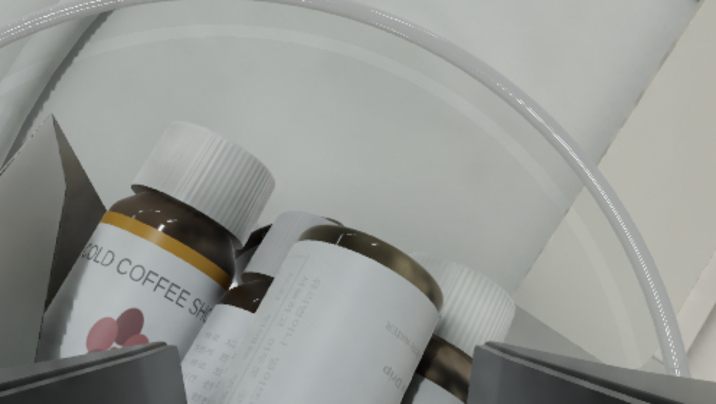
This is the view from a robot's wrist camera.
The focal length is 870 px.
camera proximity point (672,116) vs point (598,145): Point (672,116).
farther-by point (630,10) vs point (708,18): 4cm.
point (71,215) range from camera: 15cm.
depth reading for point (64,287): 14cm.
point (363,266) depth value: 12cm.
